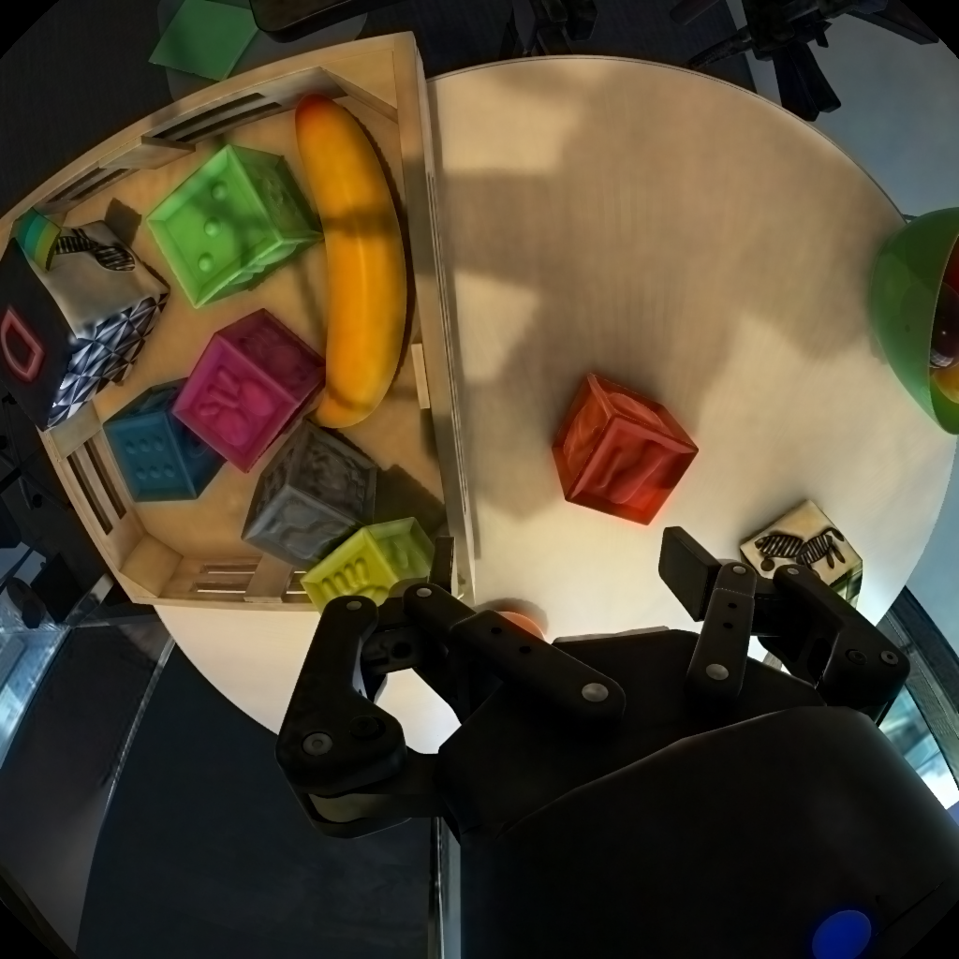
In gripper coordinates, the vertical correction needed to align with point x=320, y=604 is 0.05 metres down.
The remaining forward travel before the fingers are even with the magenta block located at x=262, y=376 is 0.03 metres.
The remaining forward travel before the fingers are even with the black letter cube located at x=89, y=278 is 0.01 metres.
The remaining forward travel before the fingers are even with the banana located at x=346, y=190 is 0.02 metres.
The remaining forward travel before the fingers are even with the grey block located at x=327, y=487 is 0.05 metres.
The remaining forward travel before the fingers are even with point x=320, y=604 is 0.03 metres.
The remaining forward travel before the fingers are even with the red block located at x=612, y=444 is 0.04 metres.
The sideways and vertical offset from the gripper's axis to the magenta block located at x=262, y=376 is 0.13 metres to the left and 0.07 metres up.
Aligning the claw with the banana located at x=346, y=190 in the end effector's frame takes 0.09 metres to the left and 0.15 metres up.
